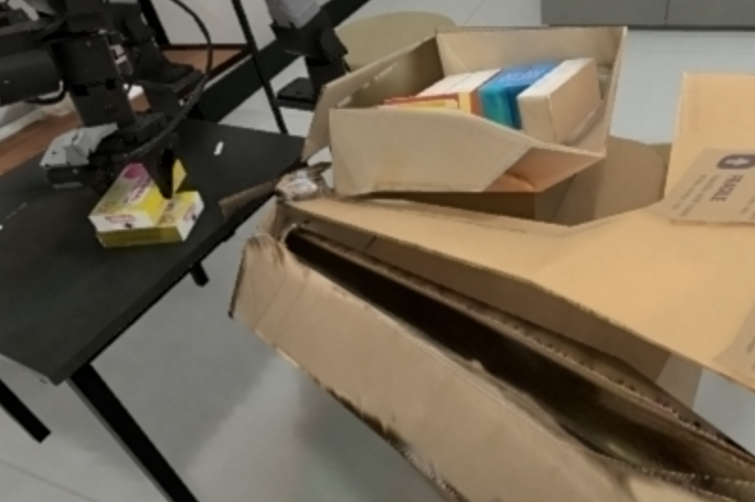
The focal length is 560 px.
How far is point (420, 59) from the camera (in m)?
0.76
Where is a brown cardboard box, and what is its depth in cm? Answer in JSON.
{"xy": [573, 463], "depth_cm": 34.7}
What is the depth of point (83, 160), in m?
0.59
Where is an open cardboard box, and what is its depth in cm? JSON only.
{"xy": [496, 162], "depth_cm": 49.6}
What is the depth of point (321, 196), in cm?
64.1
